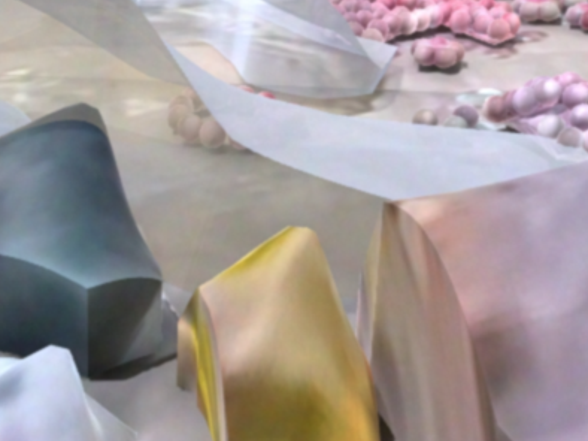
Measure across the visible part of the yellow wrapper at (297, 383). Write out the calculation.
Physical size ≈ 3.6 cm
Opposite edges: (204, 419), (365, 357)
Size in the image = √((365 − 204)² + (419 − 357)²) = 173 px
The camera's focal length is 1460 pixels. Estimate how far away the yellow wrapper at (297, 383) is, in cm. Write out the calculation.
Depth = focal length × physical size ÷ size in the image = 1460 × 3.6 ÷ 173 = 30.4 cm
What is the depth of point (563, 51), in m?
0.528
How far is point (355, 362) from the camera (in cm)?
29.7
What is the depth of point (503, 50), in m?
0.529
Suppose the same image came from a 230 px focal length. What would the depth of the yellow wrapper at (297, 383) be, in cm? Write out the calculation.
Depth = focal length × physical size ÷ size in the image = 230 × 3.6 ÷ 173 = 4.8 cm
